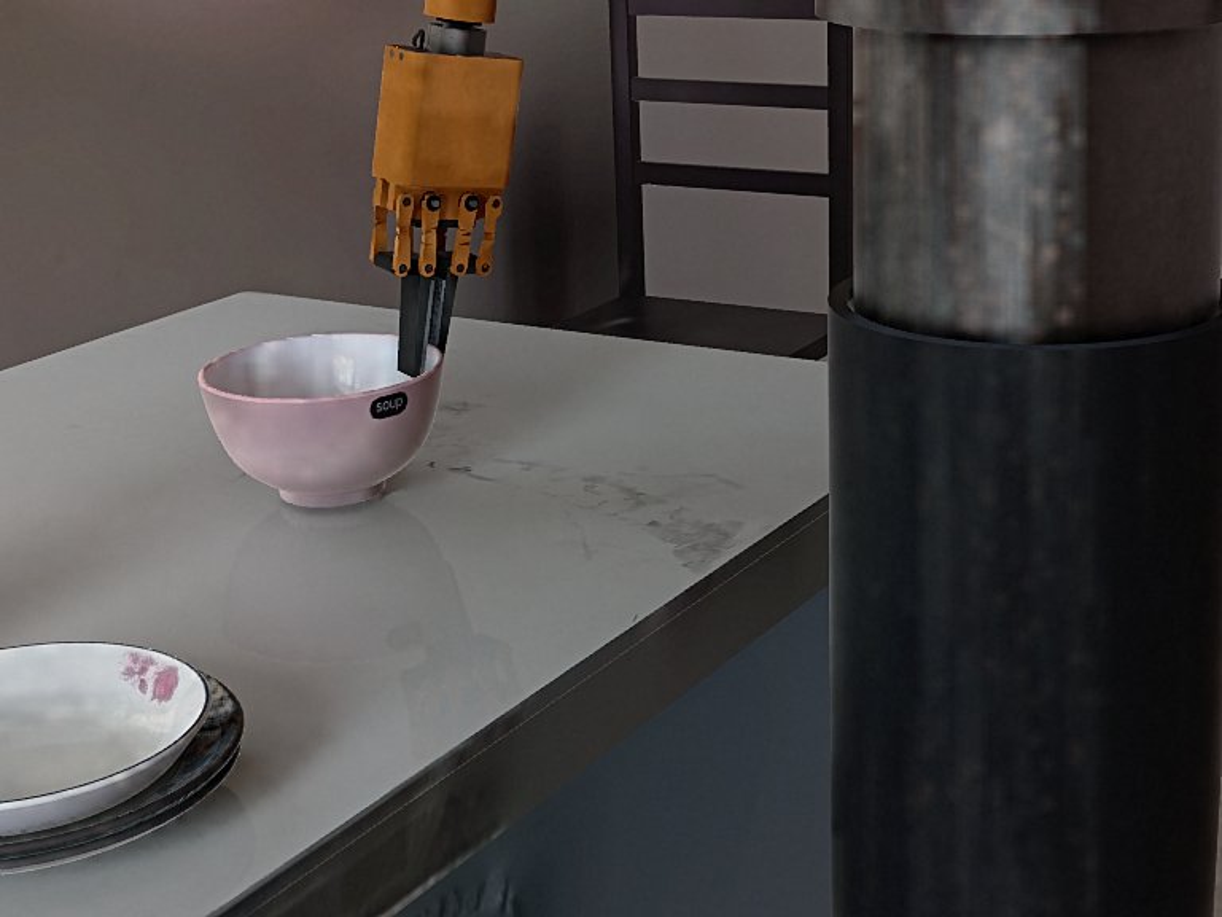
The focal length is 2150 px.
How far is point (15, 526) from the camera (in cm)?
132.2
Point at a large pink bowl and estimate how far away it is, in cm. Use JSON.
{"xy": [287, 437], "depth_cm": 127.5}
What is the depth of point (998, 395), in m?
0.76
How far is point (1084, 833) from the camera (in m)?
0.81
